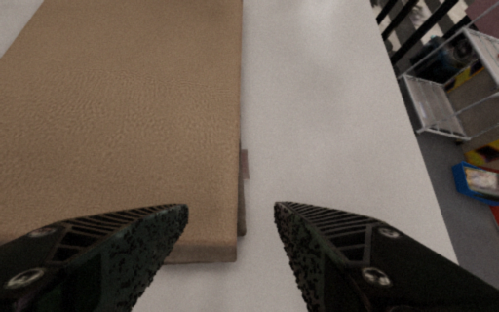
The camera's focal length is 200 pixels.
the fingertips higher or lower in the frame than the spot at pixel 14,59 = lower
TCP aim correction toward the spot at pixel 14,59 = left: 0.20 meters, up: 0.11 meters
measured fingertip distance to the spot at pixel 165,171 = 0.07 meters
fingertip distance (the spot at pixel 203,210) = 0.04 meters
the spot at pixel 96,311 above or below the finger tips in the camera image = below
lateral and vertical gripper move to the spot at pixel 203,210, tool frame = left: 0.02 meters, down: 0.01 meters
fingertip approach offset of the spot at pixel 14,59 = 0.07 meters
